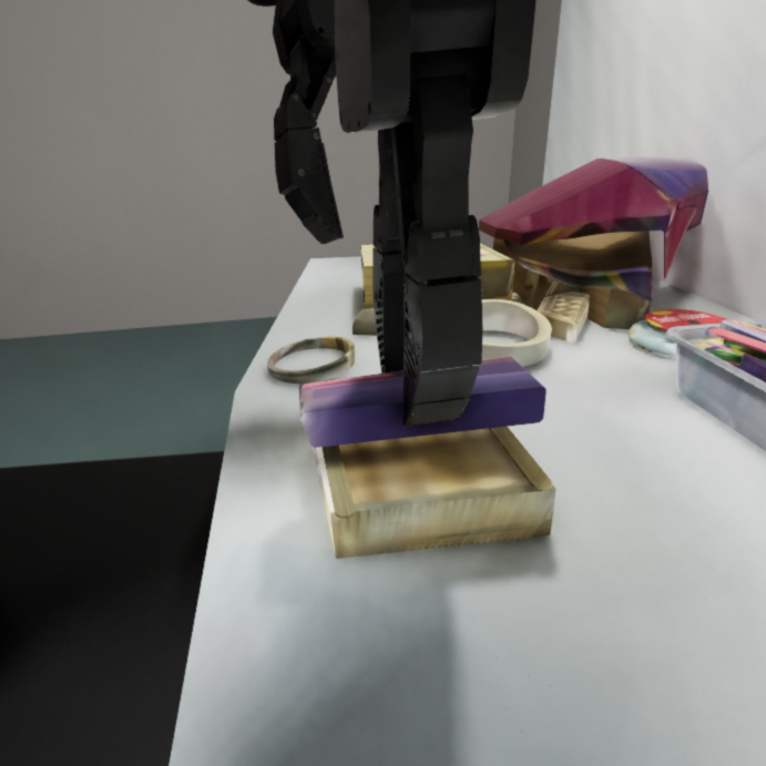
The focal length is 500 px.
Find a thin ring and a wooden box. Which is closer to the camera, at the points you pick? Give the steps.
Thin ring: at (322, 373), depth ≈ 42.6 cm
Wooden box: at (435, 490), depth ≈ 24.2 cm
Compare the depths: 24.2 < 42.6
Answer: wooden box
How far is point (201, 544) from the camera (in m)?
0.448
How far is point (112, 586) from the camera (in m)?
0.413
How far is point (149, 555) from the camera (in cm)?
44.1
